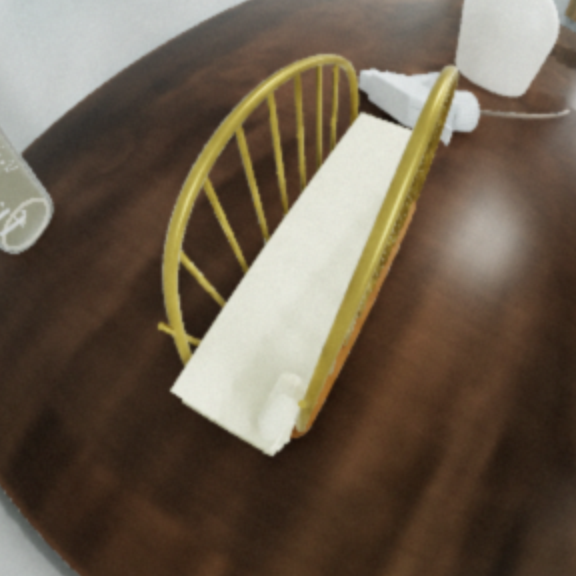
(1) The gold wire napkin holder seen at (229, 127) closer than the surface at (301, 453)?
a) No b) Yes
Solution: b
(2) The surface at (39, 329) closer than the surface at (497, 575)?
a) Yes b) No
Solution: b
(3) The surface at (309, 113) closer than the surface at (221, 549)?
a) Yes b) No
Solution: b
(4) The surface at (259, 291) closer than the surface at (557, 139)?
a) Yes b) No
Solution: a
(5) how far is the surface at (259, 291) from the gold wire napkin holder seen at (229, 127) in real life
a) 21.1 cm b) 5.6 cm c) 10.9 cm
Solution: b
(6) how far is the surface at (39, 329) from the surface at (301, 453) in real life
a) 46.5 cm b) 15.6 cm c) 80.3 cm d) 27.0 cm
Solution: b
